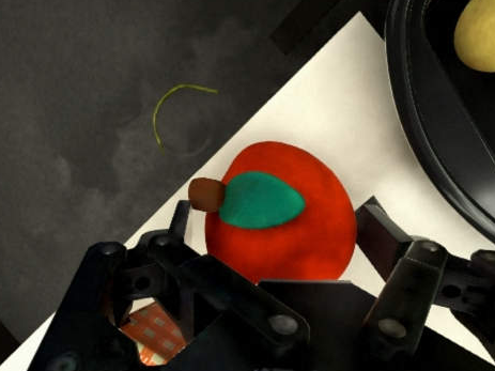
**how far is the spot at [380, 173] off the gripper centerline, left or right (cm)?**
right by 6.0 centimeters

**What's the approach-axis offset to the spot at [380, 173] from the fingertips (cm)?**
roughly 0.8 centimeters

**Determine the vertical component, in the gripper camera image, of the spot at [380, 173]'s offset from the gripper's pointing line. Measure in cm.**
up by 1.8 centimeters

